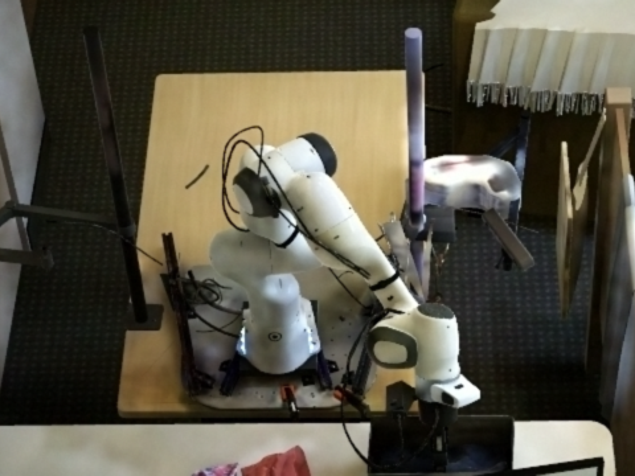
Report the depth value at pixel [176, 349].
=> Maybe 451 cm.
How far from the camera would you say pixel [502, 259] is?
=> 406 cm, roughly.
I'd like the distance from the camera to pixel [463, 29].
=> That's 518 cm.
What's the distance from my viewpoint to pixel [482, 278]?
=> About 559 cm.
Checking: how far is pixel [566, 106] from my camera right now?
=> Depth: 523 cm.
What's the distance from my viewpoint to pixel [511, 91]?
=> 524 cm, roughly.
